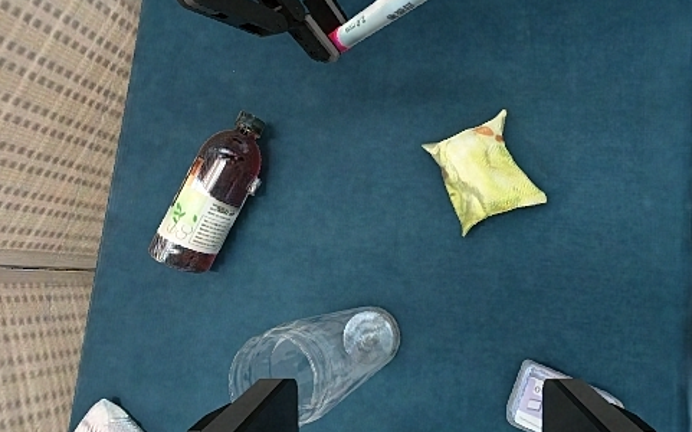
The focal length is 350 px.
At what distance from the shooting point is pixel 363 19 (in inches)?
10.21

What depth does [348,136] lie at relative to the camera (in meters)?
0.44

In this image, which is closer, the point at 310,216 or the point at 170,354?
the point at 310,216

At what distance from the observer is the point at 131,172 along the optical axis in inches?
22.03

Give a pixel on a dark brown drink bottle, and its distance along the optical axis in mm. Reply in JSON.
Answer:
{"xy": [228, 162], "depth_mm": 427}

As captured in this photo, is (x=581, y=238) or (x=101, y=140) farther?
(x=101, y=140)

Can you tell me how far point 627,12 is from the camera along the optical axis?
0.34 meters

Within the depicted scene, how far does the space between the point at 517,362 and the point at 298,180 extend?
323mm

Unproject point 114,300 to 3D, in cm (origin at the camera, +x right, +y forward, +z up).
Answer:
(-29.0, 53.1, -11.6)

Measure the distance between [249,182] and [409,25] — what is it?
265 mm

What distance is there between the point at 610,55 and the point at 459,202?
0.22m

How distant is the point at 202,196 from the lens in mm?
427

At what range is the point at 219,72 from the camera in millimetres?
533

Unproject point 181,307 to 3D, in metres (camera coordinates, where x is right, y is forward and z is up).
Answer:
(-0.194, 0.488, -0.119)

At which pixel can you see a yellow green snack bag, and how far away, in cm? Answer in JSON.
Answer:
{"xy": [475, 187], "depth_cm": 34.2}

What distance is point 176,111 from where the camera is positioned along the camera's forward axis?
54.9 cm

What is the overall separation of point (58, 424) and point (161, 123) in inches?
20.19

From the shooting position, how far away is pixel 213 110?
52.5cm

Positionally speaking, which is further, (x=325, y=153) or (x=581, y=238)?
(x=325, y=153)
